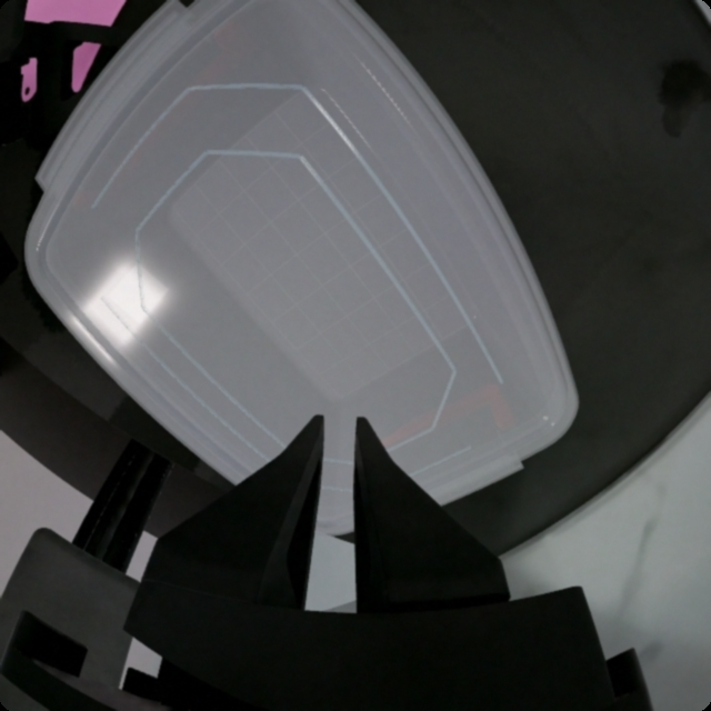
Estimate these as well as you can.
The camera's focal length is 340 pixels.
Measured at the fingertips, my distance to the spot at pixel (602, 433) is 11in.
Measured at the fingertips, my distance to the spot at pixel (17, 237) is 11in.
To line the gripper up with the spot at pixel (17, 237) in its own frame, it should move 10in to the left and 3in up.
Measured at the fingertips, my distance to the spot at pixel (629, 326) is 9in.
